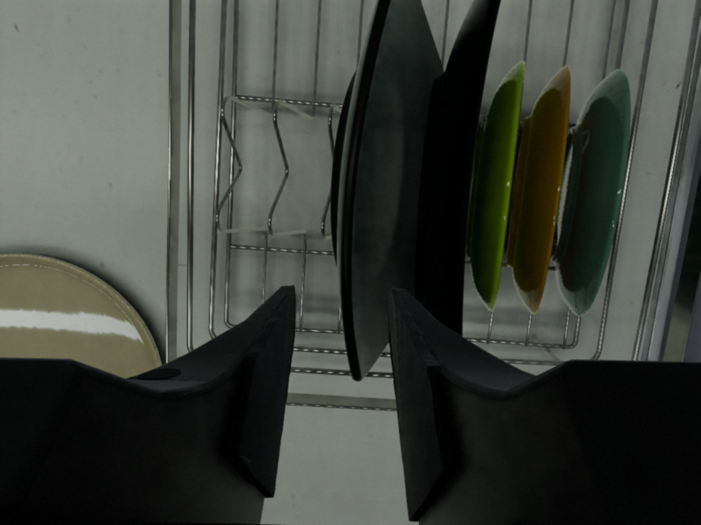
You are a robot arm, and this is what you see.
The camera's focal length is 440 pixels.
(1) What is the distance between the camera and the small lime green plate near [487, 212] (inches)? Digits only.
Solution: 9
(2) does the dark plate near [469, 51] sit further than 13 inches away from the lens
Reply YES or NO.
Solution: NO
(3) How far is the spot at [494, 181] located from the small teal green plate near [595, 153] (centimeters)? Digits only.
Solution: 6
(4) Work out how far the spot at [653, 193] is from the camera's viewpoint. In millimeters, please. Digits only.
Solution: 365
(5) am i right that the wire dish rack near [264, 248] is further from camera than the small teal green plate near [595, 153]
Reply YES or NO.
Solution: YES
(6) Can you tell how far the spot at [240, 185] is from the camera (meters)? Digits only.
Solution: 0.35
